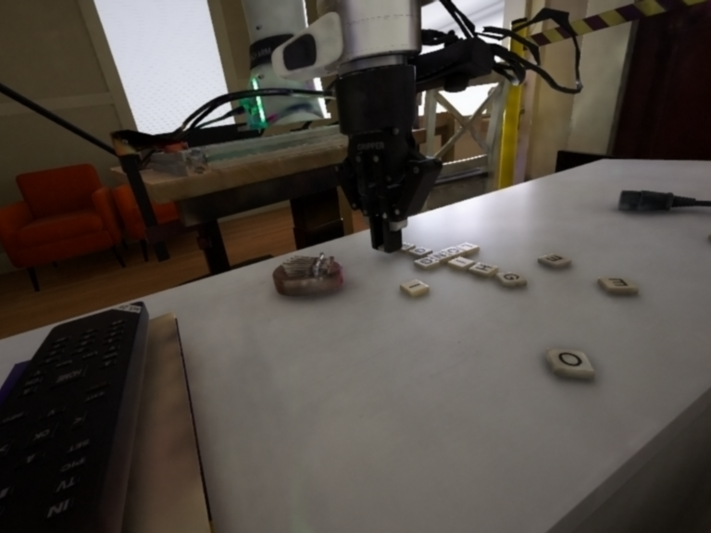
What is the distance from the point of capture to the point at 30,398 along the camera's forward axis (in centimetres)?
13.3

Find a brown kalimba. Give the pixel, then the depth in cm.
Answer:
(307, 274), 31.1 cm

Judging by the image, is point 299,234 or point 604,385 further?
point 299,234

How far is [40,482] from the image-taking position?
97 mm

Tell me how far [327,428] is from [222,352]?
113 millimetres

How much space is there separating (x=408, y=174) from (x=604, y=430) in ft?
0.717

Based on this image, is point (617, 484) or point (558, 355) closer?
point (617, 484)

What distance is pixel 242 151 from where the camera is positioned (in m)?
0.539

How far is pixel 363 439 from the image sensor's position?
0.167 m

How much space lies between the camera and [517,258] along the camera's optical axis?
34.4cm

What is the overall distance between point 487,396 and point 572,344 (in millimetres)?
76

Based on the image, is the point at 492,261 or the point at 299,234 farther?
the point at 299,234

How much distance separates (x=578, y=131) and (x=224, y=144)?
1.747 meters

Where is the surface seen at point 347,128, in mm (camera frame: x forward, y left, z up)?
(302, 10, 129)

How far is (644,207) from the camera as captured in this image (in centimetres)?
42.4

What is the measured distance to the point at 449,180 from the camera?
145.2 centimetres

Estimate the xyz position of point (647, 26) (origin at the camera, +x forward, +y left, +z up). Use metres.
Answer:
(1.363, -1.088, 0.910)

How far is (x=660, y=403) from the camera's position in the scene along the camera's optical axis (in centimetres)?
17.8
